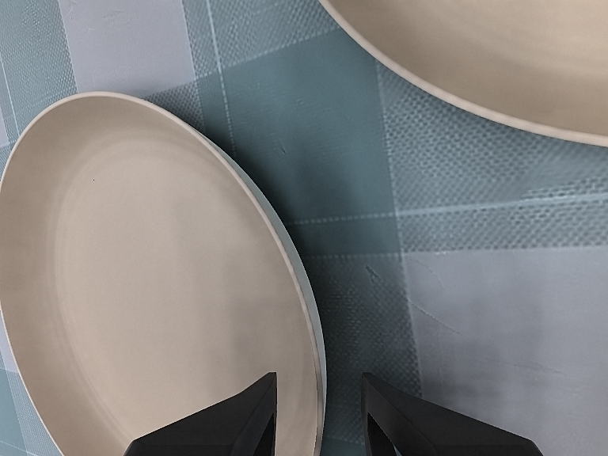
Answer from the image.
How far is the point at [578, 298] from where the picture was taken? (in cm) Close to 12.1 centimetres.
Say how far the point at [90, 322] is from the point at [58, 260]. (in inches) About 1.5 inches apart.
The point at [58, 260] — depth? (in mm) Looks like 243 millimetres.
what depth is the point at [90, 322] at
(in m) About 0.240 metres.
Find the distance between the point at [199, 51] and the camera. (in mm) Around 173 millimetres.
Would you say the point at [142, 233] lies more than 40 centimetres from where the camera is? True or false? False.
